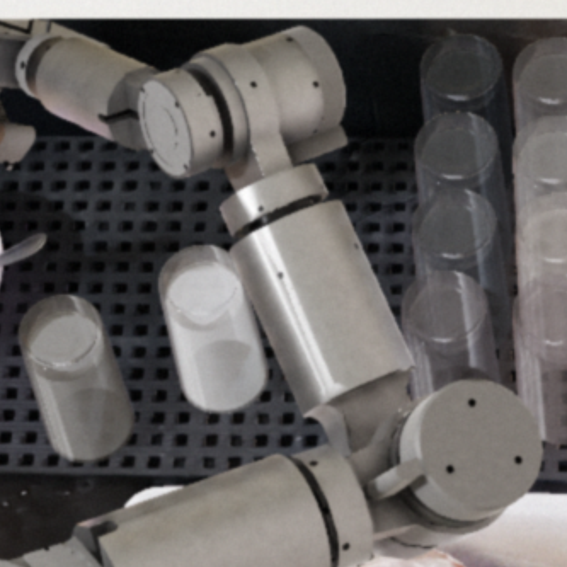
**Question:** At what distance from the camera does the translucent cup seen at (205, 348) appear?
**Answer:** 2.18 metres.

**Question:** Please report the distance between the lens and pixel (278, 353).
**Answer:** 1.87 metres.

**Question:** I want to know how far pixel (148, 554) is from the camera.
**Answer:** 1.71 metres.

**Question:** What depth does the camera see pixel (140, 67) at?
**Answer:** 1.91 metres.

